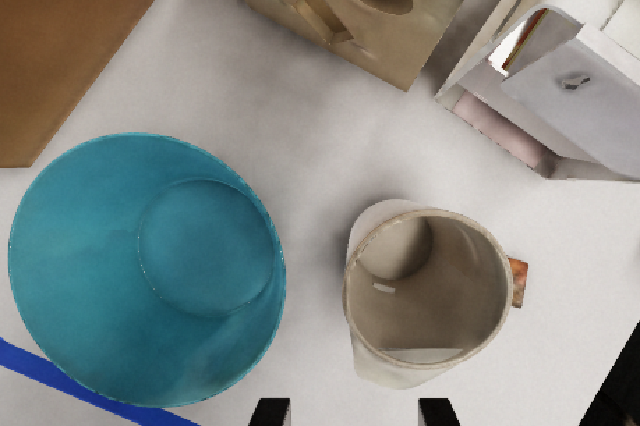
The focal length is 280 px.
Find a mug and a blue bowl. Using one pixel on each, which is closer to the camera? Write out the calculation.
Mug: at (445, 300), depth: about 18.3 cm
Blue bowl: at (191, 294), depth: about 24.4 cm
Compare the depths: 18.3 < 24.4
Answer: mug
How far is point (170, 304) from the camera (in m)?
0.244
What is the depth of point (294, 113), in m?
0.230
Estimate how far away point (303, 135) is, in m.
0.232
